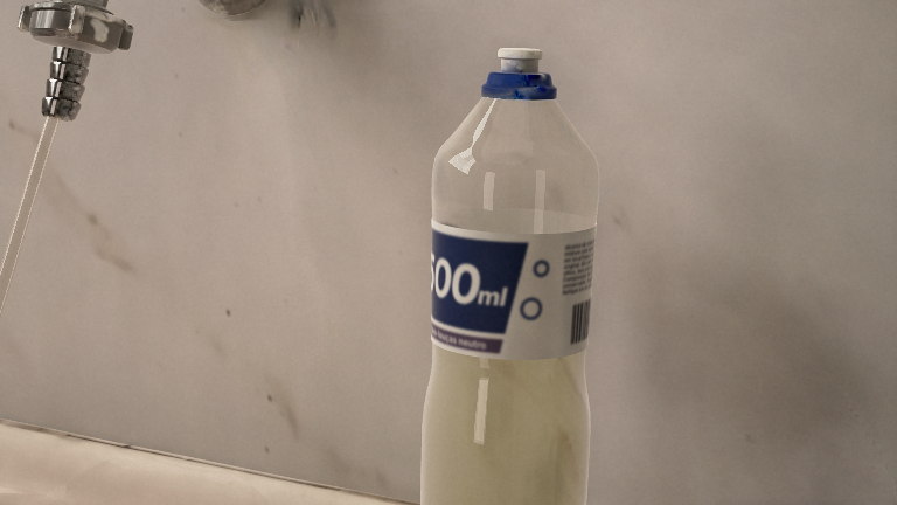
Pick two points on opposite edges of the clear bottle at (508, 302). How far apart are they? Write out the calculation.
Real size: about 5.6 cm
Endpoints: (431, 300), (590, 305)
Apparent size = sqrt((590 - 431)^2 + (305 - 300)^2) = 159 px
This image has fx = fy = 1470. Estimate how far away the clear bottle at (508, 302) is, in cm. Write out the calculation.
Depth = focal length * real size / apparent size = 1470 * 5.6 / 159 = 51.8 cm
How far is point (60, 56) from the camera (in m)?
0.53
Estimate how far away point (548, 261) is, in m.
0.49
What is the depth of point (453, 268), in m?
0.50
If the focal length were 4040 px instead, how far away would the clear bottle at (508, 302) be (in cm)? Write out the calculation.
Depth = focal length * real size / apparent size = 4040 * 5.6 / 159 = 142.3 cm
